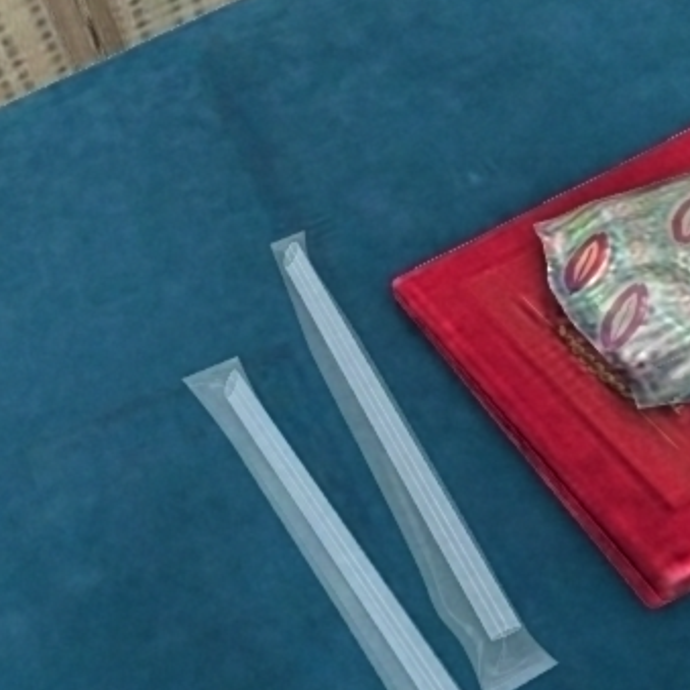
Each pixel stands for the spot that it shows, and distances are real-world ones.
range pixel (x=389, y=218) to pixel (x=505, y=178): 5 cm
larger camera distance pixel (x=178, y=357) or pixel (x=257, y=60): Pixel (x=257, y=60)
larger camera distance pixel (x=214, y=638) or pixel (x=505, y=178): Pixel (x=505, y=178)
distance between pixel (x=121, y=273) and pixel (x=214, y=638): 19 cm
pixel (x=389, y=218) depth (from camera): 33 cm
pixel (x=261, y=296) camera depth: 31 cm
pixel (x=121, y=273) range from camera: 33 cm
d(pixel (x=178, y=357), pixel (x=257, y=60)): 21 cm
